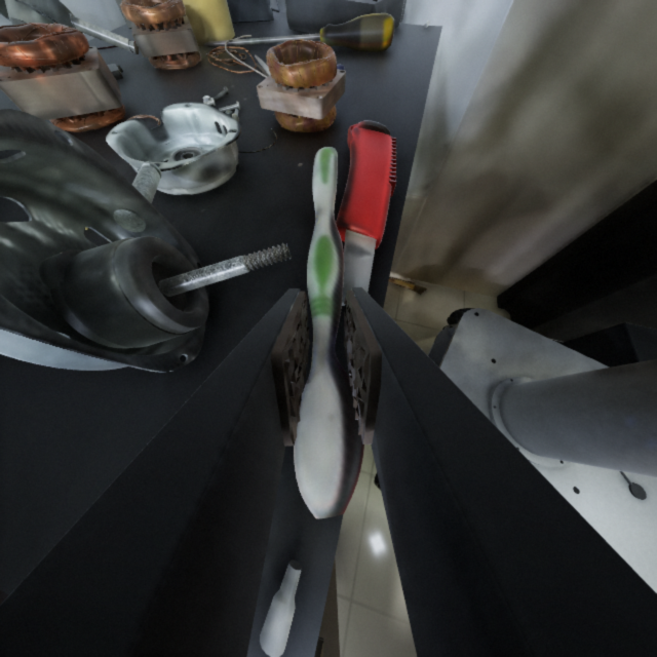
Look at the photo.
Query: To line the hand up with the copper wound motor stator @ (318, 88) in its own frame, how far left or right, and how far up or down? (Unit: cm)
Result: left by 0.5; up by 15.1
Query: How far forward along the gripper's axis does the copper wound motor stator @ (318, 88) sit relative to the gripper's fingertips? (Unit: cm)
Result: 18.0
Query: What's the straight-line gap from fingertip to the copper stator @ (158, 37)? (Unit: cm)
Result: 43.8
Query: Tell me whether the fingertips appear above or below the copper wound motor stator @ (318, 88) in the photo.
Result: below
